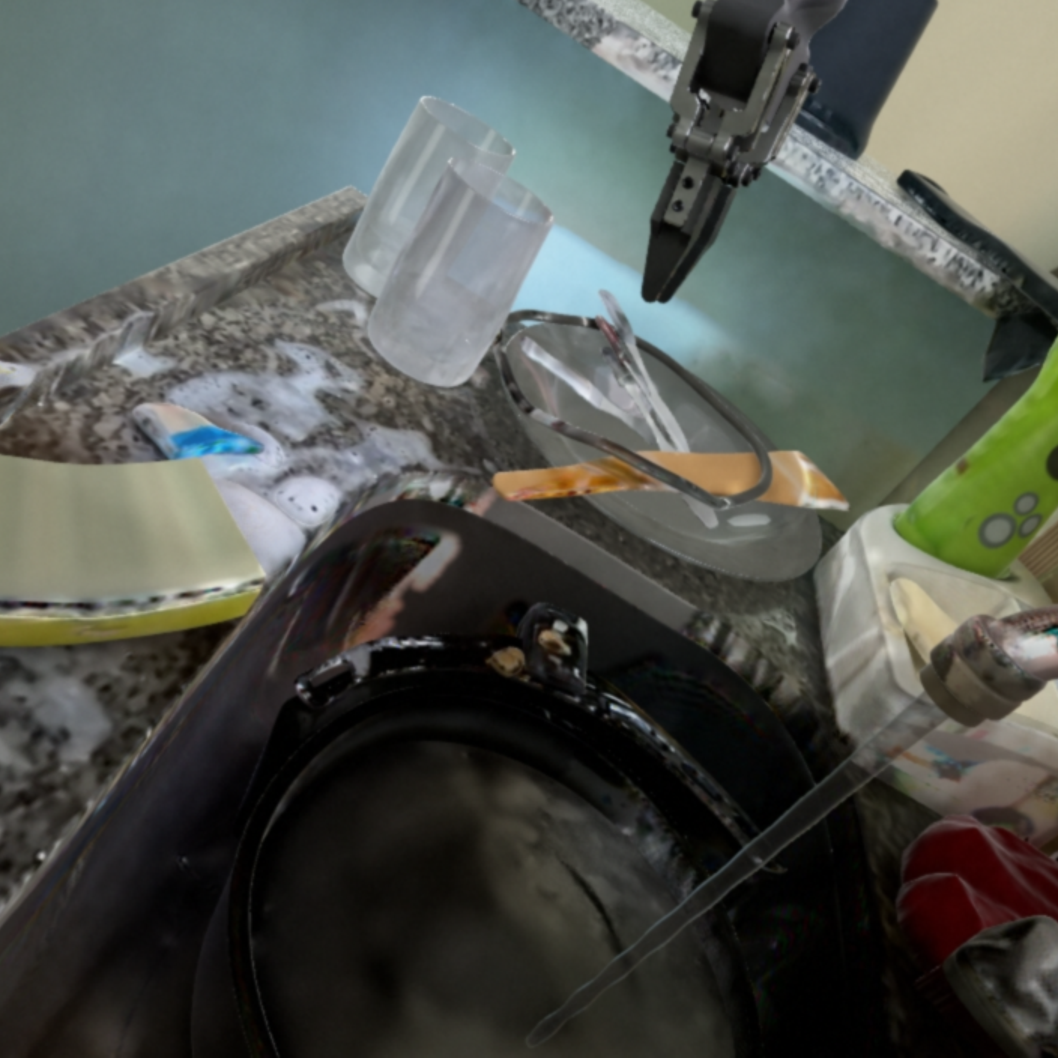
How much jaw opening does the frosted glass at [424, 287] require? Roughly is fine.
approx. 7 cm
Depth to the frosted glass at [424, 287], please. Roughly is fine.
approx. 49 cm
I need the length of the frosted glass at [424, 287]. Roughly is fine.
approx. 13 cm
